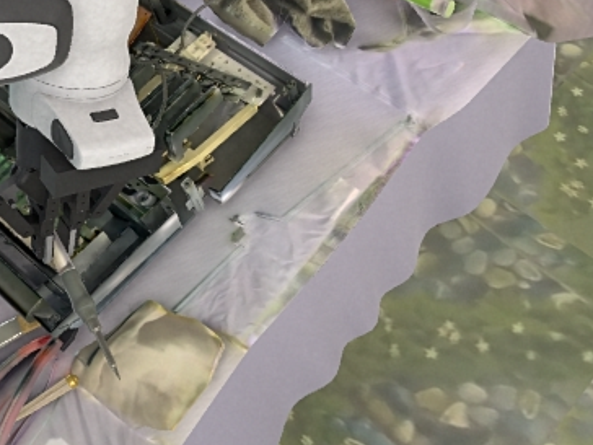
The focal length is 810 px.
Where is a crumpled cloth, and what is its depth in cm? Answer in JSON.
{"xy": [258, 18], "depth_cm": 103.9}
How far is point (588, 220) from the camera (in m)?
1.529
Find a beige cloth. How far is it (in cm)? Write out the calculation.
Location: (170, 387)
Edges: (110, 410), (186, 316)
Size in the image = √((186 - 110)² + (410 - 316)²) = 121 px
Real size ≈ 11.5 cm
Depth = focal length · real size / size in the image = 810 · 11.5 / 121 = 77.0 cm
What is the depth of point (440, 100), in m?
0.960
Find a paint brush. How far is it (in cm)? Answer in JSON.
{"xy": [18, 326], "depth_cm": 86.4}
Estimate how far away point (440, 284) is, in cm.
149.0
